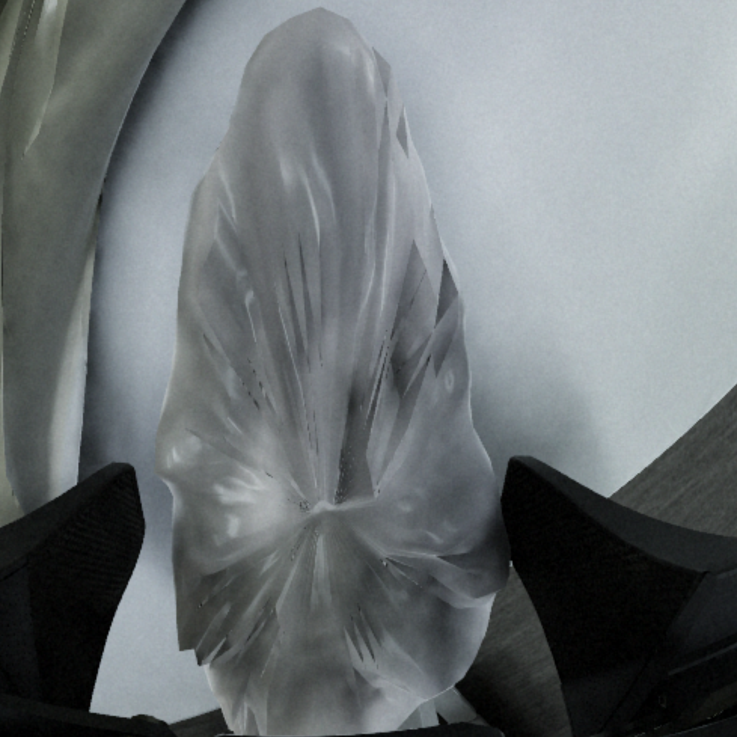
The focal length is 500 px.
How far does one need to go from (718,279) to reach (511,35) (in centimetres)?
10.8

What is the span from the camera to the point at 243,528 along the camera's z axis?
3.62 inches

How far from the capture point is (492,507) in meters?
0.105

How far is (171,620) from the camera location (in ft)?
0.503

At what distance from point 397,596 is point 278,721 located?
0.168 ft

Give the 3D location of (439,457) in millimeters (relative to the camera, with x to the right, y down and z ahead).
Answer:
(15, 19, 107)

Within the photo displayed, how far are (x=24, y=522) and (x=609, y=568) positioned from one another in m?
0.106

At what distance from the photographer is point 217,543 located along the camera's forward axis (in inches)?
3.55

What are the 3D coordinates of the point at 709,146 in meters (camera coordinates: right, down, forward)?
(0.120, -0.074, 0.133)

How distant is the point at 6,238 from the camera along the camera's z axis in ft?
0.262

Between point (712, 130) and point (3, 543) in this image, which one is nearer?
point (3, 543)

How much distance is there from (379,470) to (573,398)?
83 mm

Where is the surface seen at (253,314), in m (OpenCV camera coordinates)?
(-0.021, -0.010, 0.089)

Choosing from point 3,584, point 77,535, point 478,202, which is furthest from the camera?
point 478,202

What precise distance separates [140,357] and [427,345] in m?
0.084

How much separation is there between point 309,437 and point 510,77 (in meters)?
0.115

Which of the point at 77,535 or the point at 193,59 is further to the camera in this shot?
the point at 193,59

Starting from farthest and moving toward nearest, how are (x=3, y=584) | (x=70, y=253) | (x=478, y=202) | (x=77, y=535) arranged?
1. (x=478, y=202)
2. (x=70, y=253)
3. (x=77, y=535)
4. (x=3, y=584)

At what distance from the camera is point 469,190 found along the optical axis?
5.14 inches

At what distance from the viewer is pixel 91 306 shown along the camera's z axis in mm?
128

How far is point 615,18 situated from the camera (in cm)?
12.1

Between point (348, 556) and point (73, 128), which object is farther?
point (348, 556)

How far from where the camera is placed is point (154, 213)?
124mm
